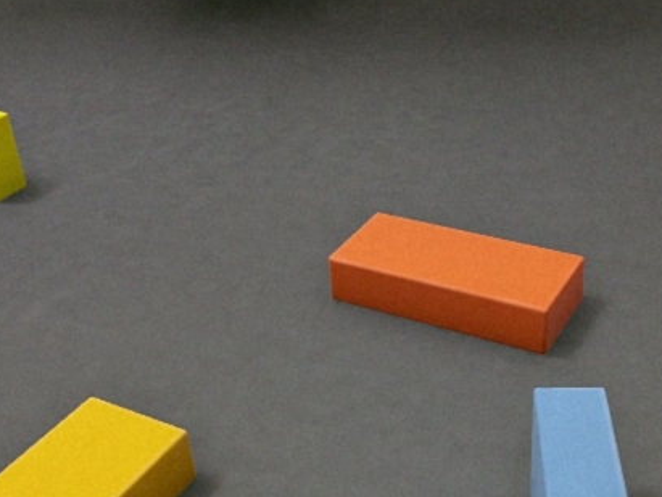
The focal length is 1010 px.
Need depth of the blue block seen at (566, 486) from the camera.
About 176 millimetres.
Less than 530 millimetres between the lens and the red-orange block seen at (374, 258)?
Yes.
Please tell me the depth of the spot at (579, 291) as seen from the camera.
About 269 millimetres.
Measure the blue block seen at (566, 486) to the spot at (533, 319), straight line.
About 79 millimetres.
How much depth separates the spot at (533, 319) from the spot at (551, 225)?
About 60 millimetres.
